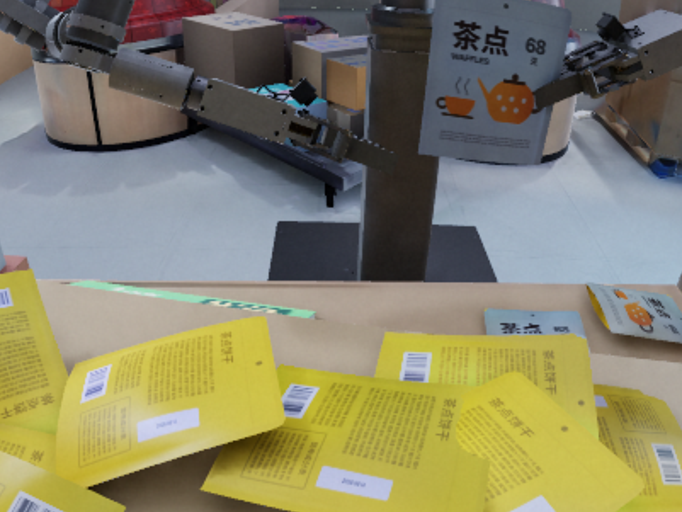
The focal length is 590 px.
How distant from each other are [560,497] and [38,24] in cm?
84.8

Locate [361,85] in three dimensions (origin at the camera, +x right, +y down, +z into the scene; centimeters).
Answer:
(9.2, -72.2, 242.3)

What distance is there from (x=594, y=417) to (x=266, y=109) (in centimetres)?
41.3

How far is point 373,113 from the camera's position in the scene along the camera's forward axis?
1047 millimetres

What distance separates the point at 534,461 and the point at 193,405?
24.2 cm

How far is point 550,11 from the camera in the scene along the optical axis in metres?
0.564

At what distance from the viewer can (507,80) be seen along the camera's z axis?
58.9 cm

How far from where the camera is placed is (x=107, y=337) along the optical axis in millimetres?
547

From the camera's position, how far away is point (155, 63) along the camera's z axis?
56.7cm

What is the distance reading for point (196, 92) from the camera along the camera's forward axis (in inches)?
22.85

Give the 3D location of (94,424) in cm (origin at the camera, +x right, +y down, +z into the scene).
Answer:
(-18.5, 12.7, 40.2)

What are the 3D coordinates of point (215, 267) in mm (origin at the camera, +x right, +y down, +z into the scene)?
(-474, 44, 2174)

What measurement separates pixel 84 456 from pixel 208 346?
5.40 inches

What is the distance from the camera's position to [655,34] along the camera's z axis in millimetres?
553

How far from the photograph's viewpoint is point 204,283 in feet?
3.092

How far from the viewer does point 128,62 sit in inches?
21.98
